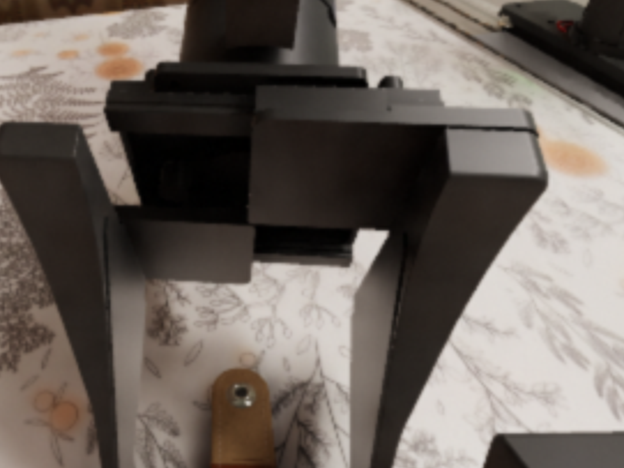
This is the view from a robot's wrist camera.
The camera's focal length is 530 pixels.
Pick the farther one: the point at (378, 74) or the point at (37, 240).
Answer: the point at (378, 74)
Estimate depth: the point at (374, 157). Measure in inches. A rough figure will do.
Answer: 5 in
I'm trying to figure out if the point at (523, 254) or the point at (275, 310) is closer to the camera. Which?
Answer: the point at (275, 310)
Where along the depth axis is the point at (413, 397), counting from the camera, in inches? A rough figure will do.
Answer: 6 in
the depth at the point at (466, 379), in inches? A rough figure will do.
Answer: 9 in
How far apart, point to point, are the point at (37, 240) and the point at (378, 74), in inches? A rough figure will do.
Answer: 14 in
